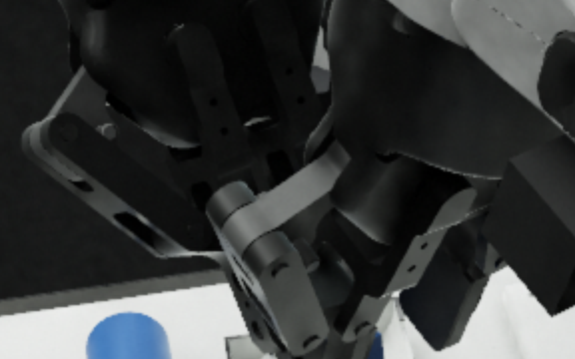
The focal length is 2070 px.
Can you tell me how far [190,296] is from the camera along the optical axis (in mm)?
873

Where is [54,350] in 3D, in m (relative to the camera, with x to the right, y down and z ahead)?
(-0.096, 0.070, 0.848)

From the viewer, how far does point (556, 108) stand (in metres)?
0.423

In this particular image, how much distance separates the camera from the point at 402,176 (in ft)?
1.642

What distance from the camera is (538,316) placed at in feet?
2.672

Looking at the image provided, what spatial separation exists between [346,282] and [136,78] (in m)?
0.095

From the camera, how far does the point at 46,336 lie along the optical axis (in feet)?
2.815

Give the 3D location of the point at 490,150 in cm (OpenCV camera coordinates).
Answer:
(4.6, -0.7, 47.1)

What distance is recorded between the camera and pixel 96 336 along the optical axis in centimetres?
79.9

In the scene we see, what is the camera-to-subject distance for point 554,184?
0.422 m

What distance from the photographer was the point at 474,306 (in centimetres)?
59.0

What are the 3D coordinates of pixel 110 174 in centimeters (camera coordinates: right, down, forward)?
(-5.1, -0.1, 59.2)

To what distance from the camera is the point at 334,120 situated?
495 millimetres
